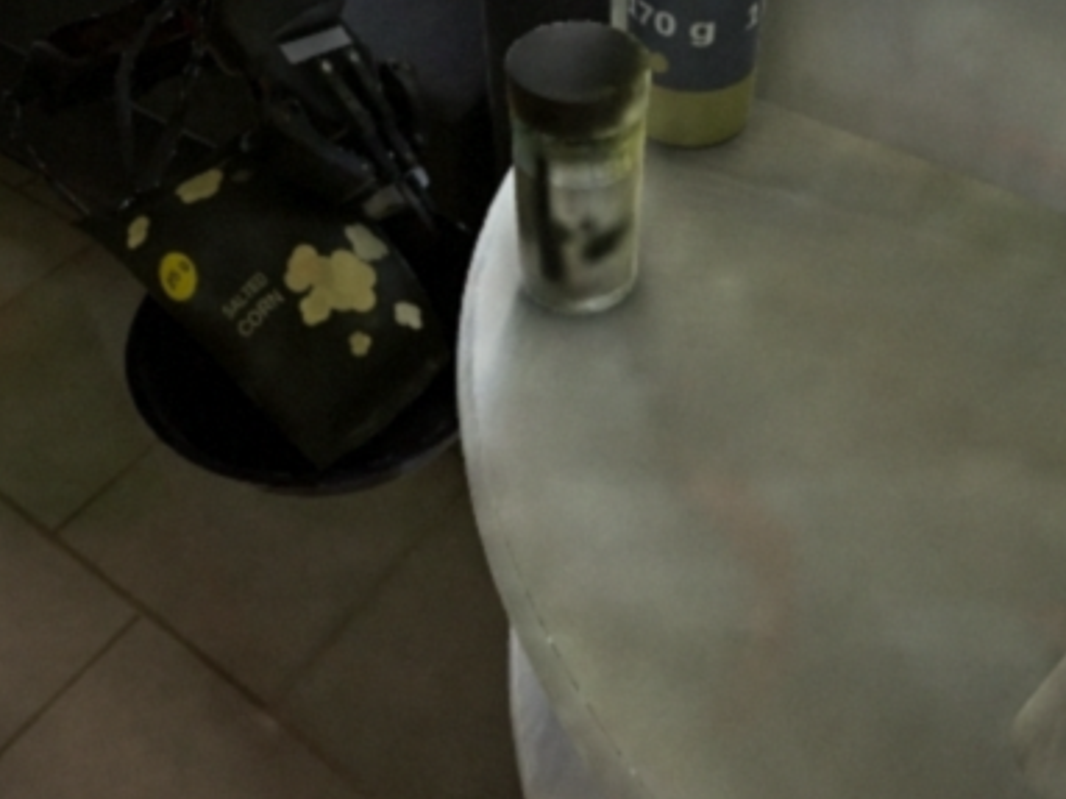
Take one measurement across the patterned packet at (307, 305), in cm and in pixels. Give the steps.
True size ≈ 16.2 cm
Edge pixels: (176, 175), (406, 403)
Size in the image = √((406 - 176)² + (403 - 175)²) = 324 px
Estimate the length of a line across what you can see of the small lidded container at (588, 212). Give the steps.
True size ≈ 4.2 cm
Edge pixels: (515, 210), (640, 215)
Size in the image = √((640 - 515)² + (215 - 210)²) = 125 px
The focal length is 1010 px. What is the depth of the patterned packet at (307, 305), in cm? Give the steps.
Distance = focal length · true size / size in the image = 1010 · 16.2 / 324 = 50.5 cm
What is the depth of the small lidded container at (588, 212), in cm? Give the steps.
Distance = focal length · true size / size in the image = 1010 · 4.2 / 125 = 33.9 cm
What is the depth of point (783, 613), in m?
0.286
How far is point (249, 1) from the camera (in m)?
0.479
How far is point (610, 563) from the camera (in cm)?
29.7
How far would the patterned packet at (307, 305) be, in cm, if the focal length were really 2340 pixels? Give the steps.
Distance = focal length · true size / size in the image = 2340 · 16.2 / 324 = 117.0 cm
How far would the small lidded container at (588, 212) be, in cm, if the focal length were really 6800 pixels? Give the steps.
Distance = focal length · true size / size in the image = 6800 · 4.2 / 125 = 228.5 cm
